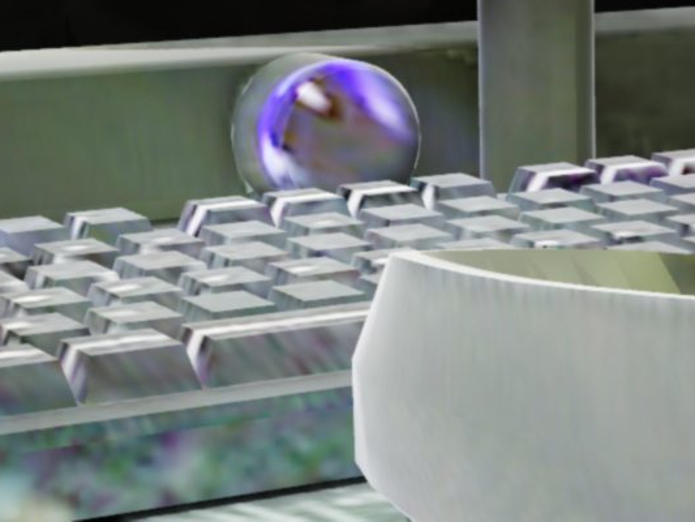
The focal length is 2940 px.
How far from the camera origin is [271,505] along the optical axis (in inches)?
20.03

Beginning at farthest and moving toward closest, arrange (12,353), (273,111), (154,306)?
(273,111), (154,306), (12,353)

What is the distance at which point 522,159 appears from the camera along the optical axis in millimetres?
803

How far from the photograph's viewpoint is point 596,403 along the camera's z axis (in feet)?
1.196

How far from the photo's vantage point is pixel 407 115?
0.796m

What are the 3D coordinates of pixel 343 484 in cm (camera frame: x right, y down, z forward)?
(-0.1, 4.0, 52.2)

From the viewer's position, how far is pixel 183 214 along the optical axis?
64.5 centimetres

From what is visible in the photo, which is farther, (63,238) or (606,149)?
(606,149)

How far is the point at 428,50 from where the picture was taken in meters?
0.834

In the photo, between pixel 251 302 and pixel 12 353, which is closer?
pixel 12 353

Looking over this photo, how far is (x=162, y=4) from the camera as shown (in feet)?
3.120

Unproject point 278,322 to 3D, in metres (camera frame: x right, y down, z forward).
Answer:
(-0.013, 0.011, 0.533)

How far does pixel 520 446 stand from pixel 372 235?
240 millimetres

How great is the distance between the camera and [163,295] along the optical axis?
1.829 feet

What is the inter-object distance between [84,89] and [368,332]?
14.64 inches

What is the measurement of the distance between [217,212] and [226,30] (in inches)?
13.08

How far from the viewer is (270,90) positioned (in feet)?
2.606

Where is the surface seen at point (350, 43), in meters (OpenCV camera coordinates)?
(0.001, -0.062, 0.837)

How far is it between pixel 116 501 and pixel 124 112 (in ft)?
1.008

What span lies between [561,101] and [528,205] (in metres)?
0.157

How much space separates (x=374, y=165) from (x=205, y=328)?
0.884 ft

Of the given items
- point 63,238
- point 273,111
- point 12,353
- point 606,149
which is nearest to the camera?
point 12,353

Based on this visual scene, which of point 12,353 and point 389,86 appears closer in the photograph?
point 12,353
